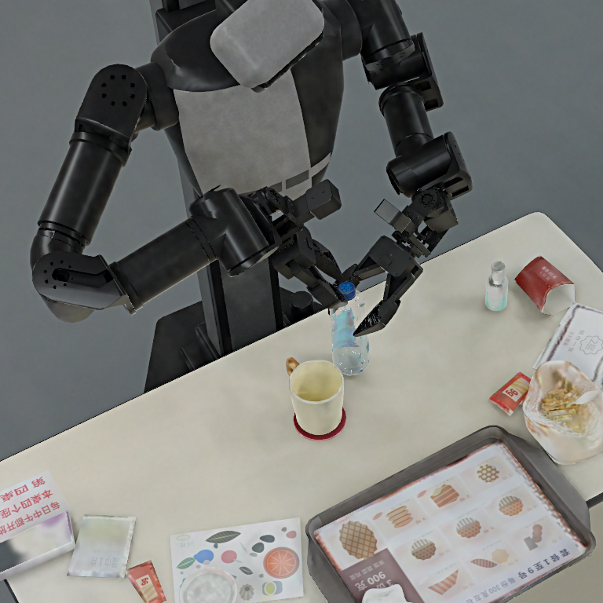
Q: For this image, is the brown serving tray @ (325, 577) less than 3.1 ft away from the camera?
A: No
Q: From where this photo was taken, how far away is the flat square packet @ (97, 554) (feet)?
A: The flat square packet @ (97, 554) sits about 7 ft away.
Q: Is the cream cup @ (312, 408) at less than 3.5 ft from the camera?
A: No
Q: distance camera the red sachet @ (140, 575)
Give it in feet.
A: Close to 7 ft.
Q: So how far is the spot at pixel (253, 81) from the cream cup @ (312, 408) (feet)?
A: Around 2 ft.
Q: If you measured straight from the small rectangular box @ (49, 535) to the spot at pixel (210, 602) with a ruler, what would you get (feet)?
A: That's roughly 1 ft.
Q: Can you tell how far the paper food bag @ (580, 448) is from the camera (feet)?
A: About 8 ft from the camera.
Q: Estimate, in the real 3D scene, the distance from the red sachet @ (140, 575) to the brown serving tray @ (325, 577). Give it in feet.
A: Somewhere around 1 ft.
